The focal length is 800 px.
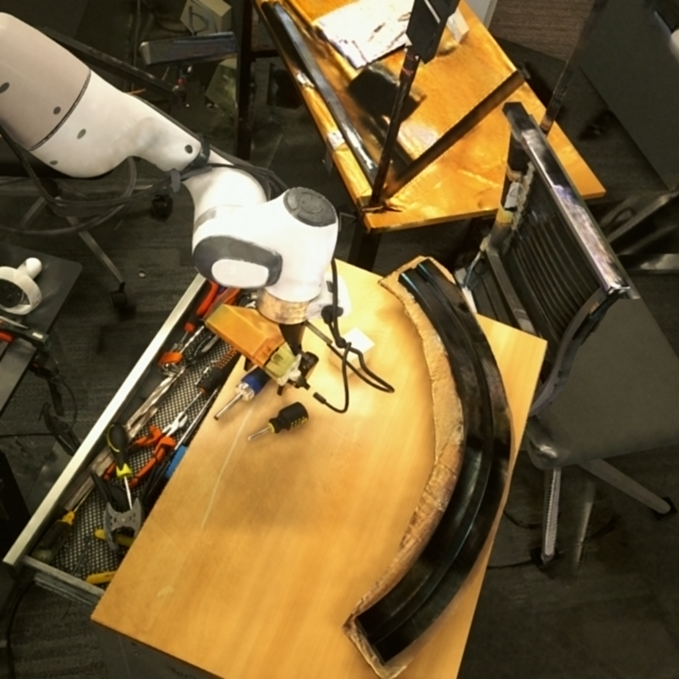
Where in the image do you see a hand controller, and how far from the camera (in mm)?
(15, 288), 1393 mm

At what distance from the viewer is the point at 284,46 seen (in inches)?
79.35

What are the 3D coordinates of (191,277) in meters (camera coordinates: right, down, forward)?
(-0.456, -0.192, 2.465)

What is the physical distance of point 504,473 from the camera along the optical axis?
44.07 inches

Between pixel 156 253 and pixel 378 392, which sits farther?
pixel 156 253

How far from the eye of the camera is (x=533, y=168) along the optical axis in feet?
5.028

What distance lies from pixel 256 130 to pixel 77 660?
6.195 ft

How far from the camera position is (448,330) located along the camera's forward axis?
4.109 ft

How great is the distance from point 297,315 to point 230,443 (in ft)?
0.770

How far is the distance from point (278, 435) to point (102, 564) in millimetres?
313

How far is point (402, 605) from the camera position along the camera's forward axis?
99.4cm

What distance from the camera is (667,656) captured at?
1.984m

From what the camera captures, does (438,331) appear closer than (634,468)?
Yes

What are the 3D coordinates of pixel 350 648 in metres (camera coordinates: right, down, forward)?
(0.014, 0.396, 1.019)

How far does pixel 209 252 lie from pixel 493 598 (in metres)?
1.401

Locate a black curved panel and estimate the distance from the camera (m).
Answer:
(416,601), 1.009 m

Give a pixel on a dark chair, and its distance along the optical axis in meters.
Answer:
(626, 406), 1.820 meters

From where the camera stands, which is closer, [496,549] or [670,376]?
[670,376]

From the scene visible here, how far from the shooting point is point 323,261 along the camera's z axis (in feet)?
3.277

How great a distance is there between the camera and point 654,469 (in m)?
2.305
